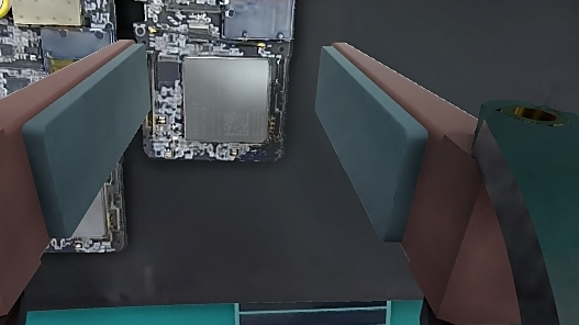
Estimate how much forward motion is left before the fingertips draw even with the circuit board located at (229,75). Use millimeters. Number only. 63
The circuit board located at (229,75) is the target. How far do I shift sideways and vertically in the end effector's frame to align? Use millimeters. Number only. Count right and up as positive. [-3, -17]
